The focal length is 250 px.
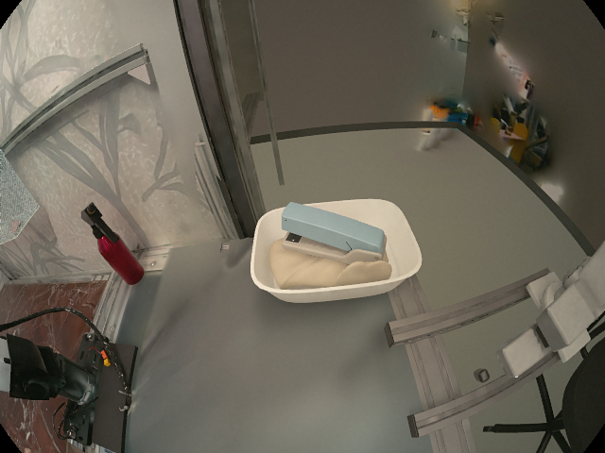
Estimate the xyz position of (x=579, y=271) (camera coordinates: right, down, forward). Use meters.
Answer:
(0.243, 0.039, 0.116)

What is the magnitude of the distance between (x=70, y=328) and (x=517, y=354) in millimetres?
692

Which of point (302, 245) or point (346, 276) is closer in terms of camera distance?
point (346, 276)

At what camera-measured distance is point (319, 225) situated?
0.316m

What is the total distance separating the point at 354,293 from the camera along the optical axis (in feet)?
1.047

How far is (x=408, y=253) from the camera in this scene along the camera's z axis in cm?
34.3

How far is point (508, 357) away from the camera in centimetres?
12.9

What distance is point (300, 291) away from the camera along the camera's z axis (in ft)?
0.973

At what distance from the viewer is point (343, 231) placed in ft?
1.016

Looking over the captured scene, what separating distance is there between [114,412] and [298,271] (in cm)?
36.3

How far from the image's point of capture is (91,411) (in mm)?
201

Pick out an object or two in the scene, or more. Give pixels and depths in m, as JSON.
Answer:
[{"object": "light blue stapler", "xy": [342, 232], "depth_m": 0.309}]

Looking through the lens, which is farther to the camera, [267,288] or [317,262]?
[317,262]

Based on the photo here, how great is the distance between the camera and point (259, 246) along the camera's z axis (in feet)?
1.218

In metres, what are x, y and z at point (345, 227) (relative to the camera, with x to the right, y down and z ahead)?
(0.055, 0.002, 0.314)

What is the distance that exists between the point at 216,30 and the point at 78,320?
622mm

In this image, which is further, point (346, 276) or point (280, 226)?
point (280, 226)

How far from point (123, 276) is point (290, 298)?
0.323 m
